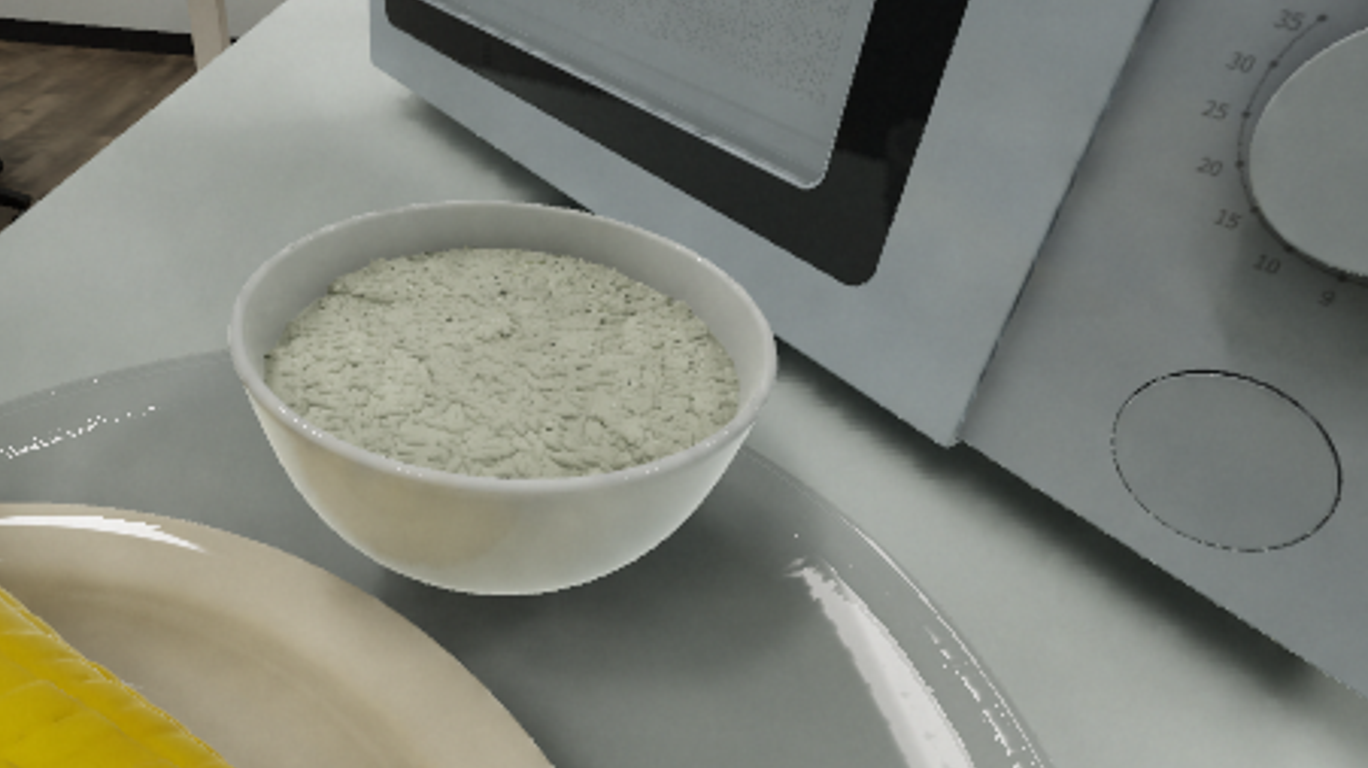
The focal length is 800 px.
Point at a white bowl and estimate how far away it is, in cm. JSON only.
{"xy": [398, 514], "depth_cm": 11.8}
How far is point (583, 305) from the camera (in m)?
0.169
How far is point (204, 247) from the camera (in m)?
0.279
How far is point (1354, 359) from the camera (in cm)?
13.8
